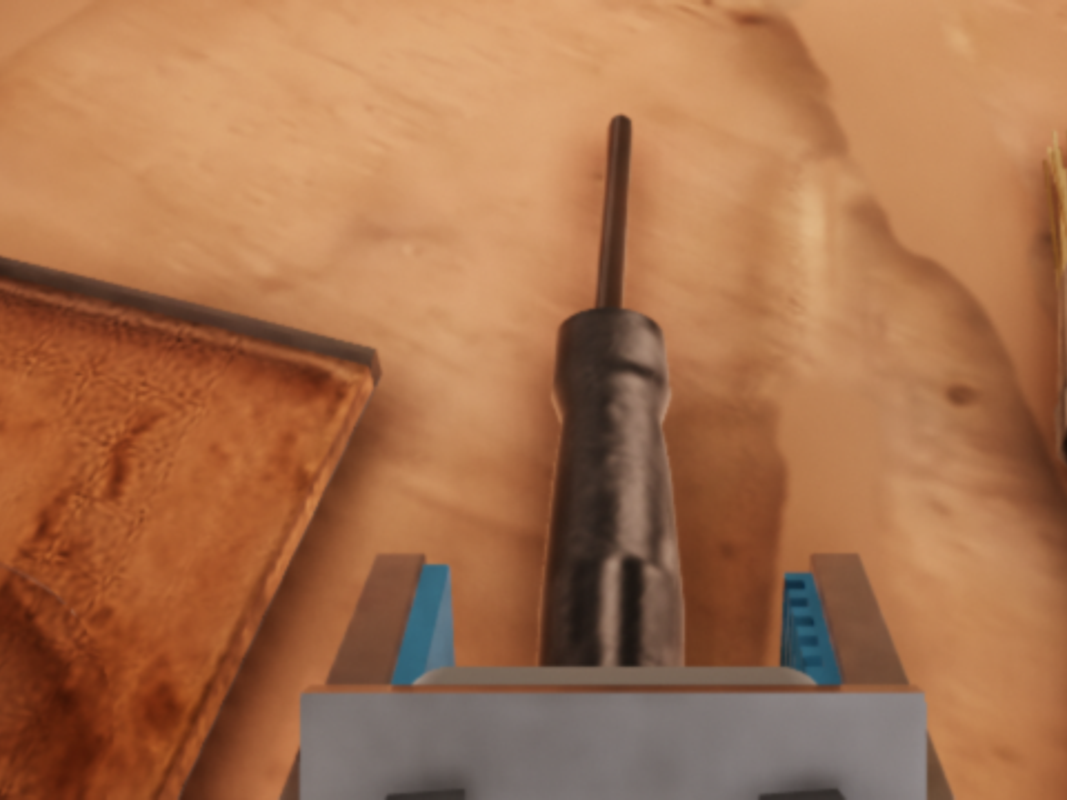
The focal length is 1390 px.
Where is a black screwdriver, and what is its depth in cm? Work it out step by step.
Location: (601, 443)
Endpoints: (551, 390), (671, 390)
Apparent size = 671 − 551 = 120 px
Actual size ≈ 1.8 cm
Distance from the camera = focal length × actual size / apparent size = 1390 × 1.8 / 120 = 20.9 cm
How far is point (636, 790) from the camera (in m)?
0.060
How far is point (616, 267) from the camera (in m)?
0.220
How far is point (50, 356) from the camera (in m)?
0.205
